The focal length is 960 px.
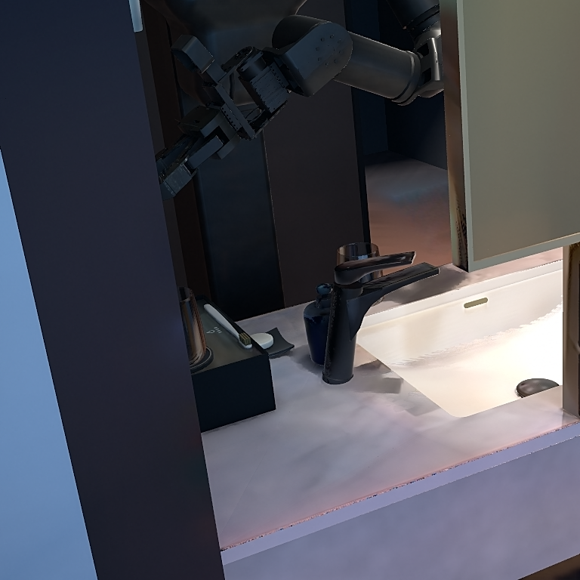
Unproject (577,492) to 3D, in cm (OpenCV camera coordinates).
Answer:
(36.7, 25.9, 122.1)

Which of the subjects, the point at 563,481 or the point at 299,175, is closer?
the point at 563,481

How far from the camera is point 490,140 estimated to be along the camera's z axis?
1.015 meters

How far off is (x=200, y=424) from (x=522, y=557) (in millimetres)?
448

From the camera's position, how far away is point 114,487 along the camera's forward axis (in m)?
0.931

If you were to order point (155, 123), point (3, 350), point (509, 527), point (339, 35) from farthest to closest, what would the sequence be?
point (155, 123), point (339, 35), point (509, 527), point (3, 350)

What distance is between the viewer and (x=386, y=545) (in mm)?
1117

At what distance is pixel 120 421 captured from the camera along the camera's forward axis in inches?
35.92

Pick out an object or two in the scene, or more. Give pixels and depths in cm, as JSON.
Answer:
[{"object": "black tap", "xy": [347, 316], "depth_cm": 131.6}, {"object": "dark tap lever", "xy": [353, 269], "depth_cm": 129.3}, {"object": "white toothbrush", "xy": [242, 336], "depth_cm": 131.0}]

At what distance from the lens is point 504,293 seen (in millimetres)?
1666

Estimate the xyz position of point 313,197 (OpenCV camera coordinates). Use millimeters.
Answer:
(71, -278, 2870)

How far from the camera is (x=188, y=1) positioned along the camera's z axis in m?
1.437

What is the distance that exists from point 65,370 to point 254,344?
45.9 cm

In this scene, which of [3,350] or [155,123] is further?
[155,123]

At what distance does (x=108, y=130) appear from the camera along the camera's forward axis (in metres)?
0.825

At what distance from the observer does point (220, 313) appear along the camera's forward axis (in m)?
1.421

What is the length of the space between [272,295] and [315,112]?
3.475 feet

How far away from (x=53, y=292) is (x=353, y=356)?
0.587 meters
